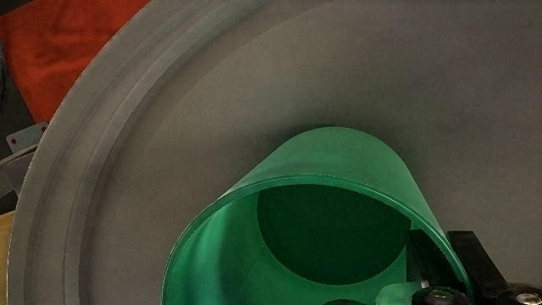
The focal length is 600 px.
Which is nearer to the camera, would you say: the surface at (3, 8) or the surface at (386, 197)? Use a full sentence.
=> Of the surface at (386, 197) and the surface at (3, 8), the one nearer the lens is the surface at (386, 197).
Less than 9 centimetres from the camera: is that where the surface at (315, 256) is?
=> no
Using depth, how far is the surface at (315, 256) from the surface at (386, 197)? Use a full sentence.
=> Measured point to point, the surface at (315, 256) and the surface at (386, 197) are 8.9 centimetres apart.
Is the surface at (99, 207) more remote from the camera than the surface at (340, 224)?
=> yes
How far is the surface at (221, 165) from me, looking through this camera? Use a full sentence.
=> The surface at (221, 165) sits 22.8 centimetres from the camera.
